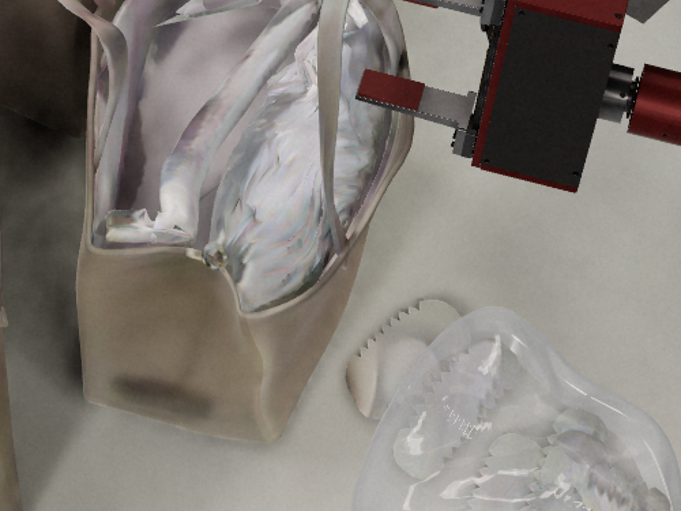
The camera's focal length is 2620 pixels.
**Question:** I want to know how far the upright stuffed beige tote at x=225, y=74 is from the camera. Round it.
**Answer:** 1.9 m

**Question:** What is the direct line distance between the point at x=514, y=166 and the point at x=198, y=393? Round it.
**Answer:** 0.3 m

**Question:** Next, the distance between the point at x=644, y=303 and the upright stuffed beige tote at x=225, y=74. Round it.
**Answer:** 0.4 m

**Question:** depth of the point at x=198, y=393
Round it.
**Answer:** 2.0 m

**Question:** For the point at x=405, y=11 and the point at x=565, y=112, which is farther from the camera?
**Answer:** the point at x=405, y=11

**Question:** If you stretched a string from the point at x=565, y=112 straight to the point at x=283, y=468, how long would it be? Round it.
**Answer:** 0.5 m

